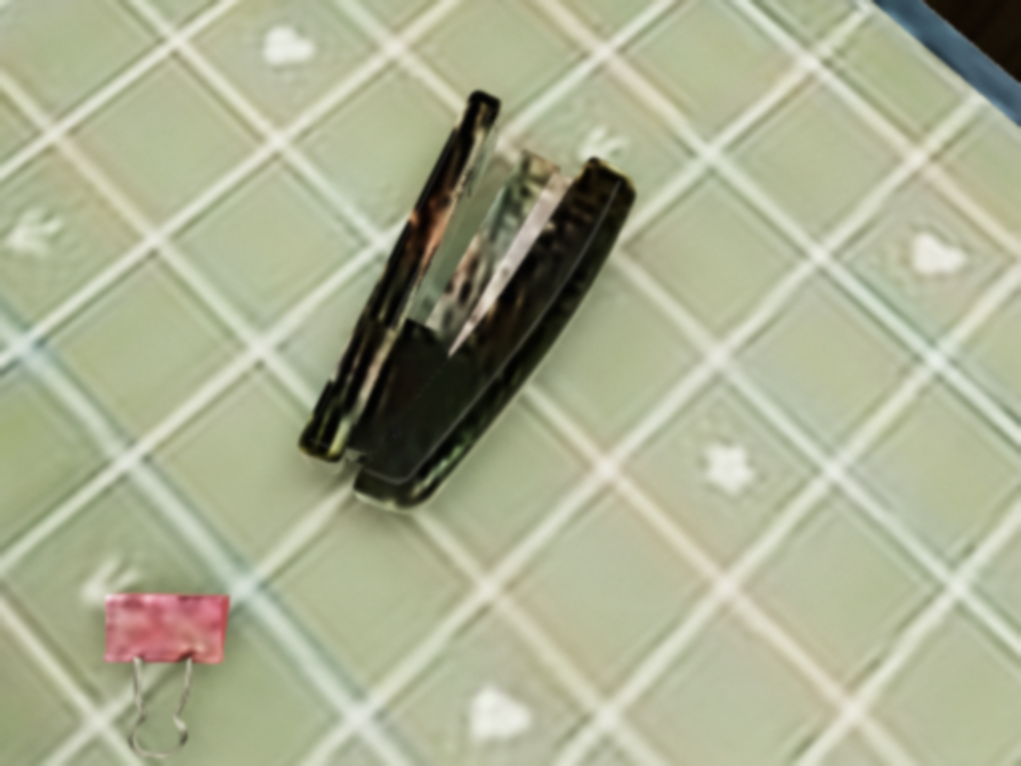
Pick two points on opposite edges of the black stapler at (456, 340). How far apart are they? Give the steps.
Real size ≈ 11.2 cm
Edges: (374, 505), (547, 159)
Apparent size = √((547 - 374)² + (505 - 159)²) = 387 px
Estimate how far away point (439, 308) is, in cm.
26.1
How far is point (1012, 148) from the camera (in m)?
0.314
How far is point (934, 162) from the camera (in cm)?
31.0
